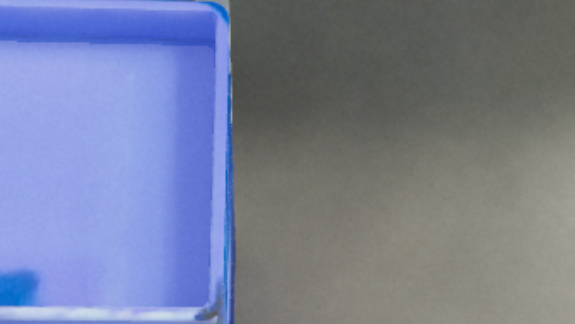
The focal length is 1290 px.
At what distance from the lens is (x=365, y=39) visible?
1.94 m

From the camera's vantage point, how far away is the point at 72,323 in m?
1.06

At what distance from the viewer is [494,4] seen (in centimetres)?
196.2

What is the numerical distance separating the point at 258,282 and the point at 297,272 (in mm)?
57

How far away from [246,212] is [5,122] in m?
0.73

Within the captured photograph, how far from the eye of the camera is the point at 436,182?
1862mm

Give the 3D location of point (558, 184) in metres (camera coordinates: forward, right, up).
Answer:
(1.867, 0.396, -0.032)

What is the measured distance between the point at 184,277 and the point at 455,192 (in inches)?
32.79

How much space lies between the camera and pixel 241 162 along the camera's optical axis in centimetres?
186.3

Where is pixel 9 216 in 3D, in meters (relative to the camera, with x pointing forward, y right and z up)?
(1.109, -0.237, -0.046)

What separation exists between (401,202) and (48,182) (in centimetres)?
81.9

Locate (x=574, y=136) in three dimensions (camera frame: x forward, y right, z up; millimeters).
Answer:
(1893, 424, 38)

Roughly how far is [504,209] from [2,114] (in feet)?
3.00

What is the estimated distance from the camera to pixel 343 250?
182.4cm

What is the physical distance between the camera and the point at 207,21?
1129 millimetres

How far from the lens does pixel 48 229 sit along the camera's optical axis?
110.6cm

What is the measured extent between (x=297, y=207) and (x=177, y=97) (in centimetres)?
71.2

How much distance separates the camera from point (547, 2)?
196.5cm
